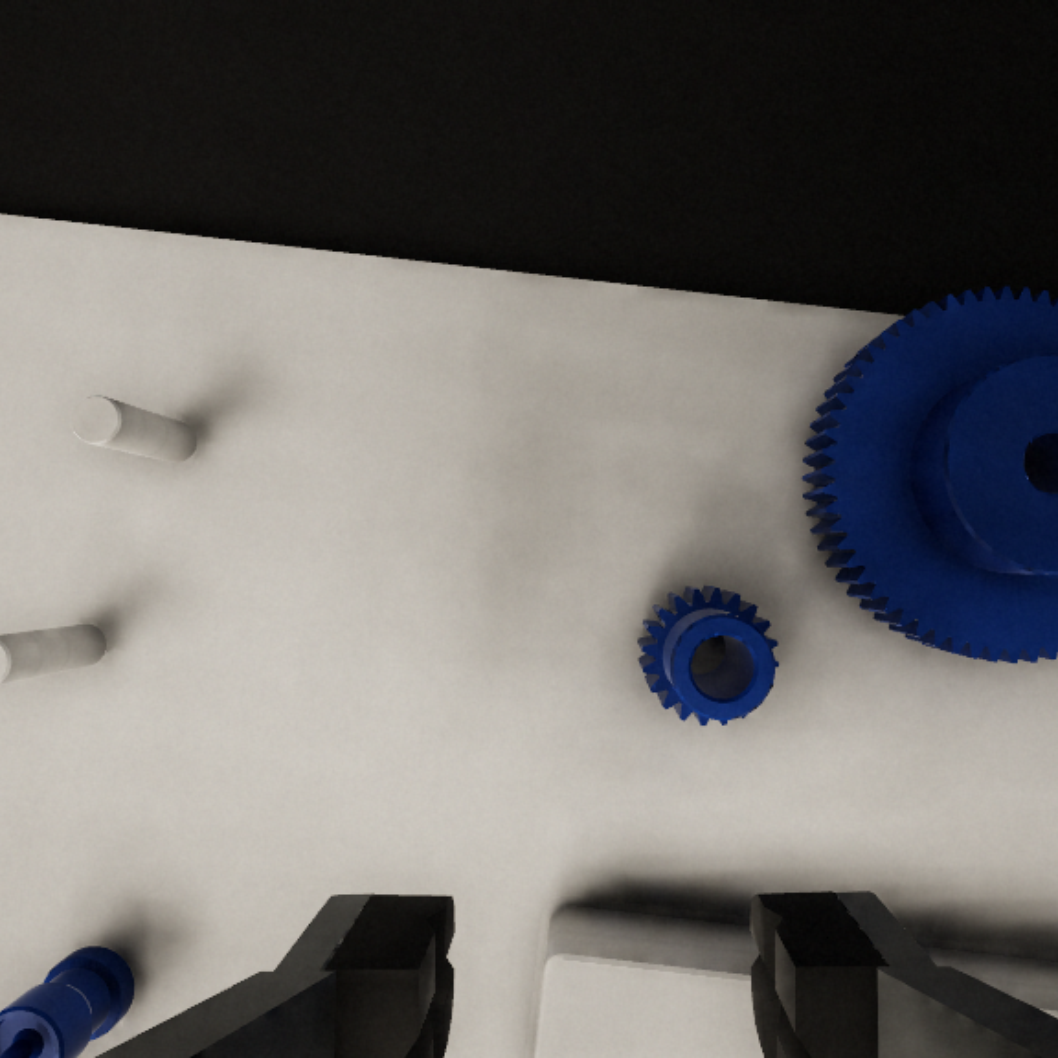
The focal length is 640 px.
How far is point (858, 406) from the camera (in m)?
0.106
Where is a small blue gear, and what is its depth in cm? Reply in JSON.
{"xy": [742, 673], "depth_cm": 9.9}
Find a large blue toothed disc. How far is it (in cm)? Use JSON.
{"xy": [948, 496], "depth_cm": 9.5}
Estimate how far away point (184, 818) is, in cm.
11.3
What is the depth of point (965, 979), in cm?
6.1
